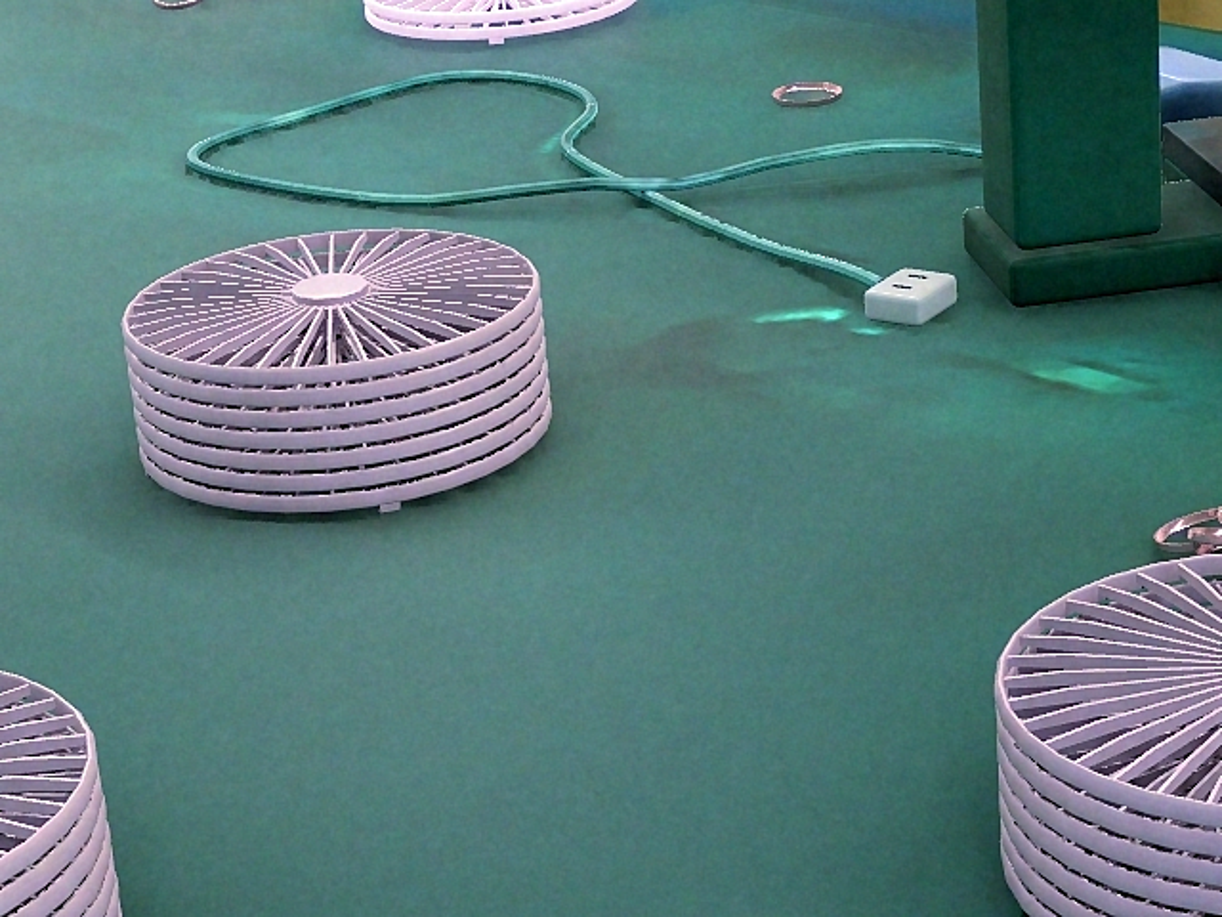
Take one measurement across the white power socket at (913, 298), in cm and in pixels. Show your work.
Actual size ~ 3.5 cm
Endpoints: (865, 298), (956, 298)
Apparent size = 956 - 865 = 91 px
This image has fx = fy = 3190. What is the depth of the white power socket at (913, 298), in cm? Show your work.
Depth = focal length * actual size / apparent size = 3190 * 3.5 / 91 = 122.7 cm
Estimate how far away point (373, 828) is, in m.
0.837
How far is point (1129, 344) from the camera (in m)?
1.120
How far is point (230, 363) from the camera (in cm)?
102.2
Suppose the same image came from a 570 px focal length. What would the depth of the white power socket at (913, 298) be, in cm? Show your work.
Depth = focal length * actual size / apparent size = 570 * 3.5 / 91 = 21.9 cm
